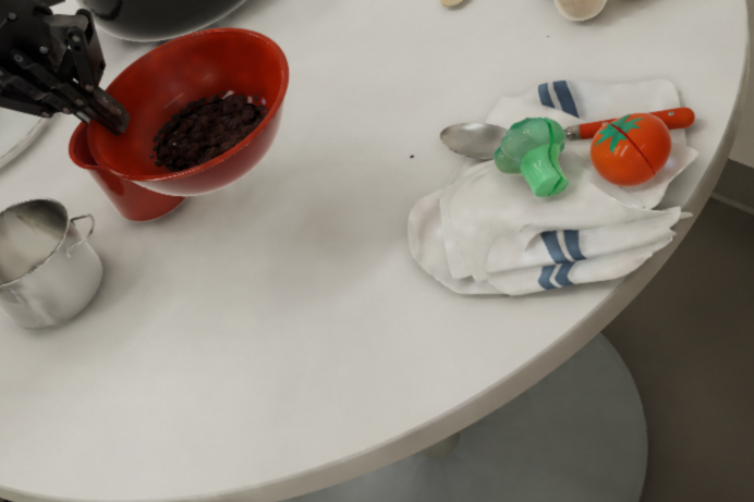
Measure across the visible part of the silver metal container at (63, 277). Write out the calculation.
True size ≈ 9.9 cm
Edges: (2, 311), (67, 210)
Size in pixels = √((67 − 2)² + (311 − 210)²) = 120 px
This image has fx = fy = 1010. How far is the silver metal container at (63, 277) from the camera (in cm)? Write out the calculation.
Depth = focal length × true size ÷ size in pixels = 1010 × 9.9 ÷ 120 = 83.3 cm
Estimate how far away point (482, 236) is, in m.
0.740
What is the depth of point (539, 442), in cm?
144.1
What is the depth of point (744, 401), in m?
1.419
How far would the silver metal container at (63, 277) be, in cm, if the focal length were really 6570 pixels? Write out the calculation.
Depth = focal length × true size ÷ size in pixels = 6570 × 9.9 ÷ 120 = 542.0 cm
